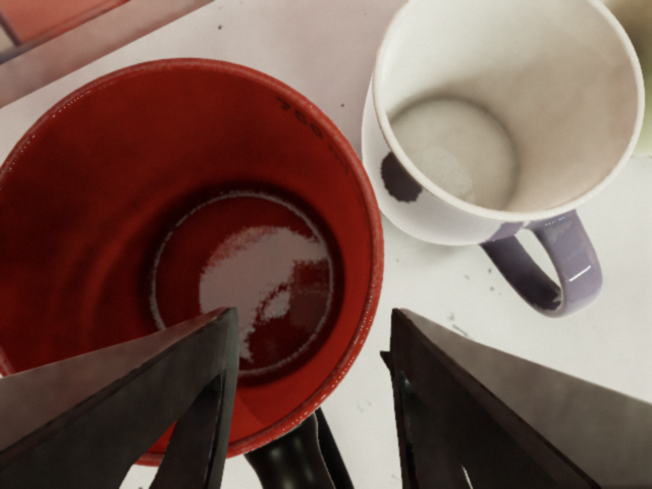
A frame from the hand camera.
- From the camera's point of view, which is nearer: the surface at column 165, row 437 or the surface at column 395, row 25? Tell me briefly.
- Going with the surface at column 165, row 437.
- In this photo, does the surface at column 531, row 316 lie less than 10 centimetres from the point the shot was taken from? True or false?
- false
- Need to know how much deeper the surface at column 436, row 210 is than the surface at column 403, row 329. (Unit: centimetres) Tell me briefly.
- By about 7.8 centimetres.
